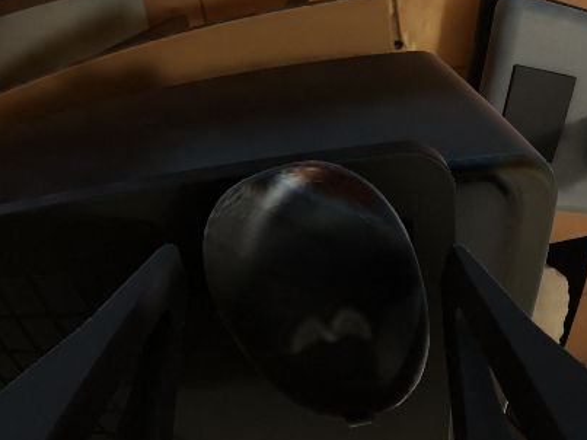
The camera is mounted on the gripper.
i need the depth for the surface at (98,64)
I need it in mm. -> Roughly 268 millimeters.
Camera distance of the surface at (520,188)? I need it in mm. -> Roughly 129 millimeters.
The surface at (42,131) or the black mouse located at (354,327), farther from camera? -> The surface at (42,131).
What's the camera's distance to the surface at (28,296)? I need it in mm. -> Roughly 135 millimeters.
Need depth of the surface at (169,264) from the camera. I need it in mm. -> Roughly 101 millimeters.
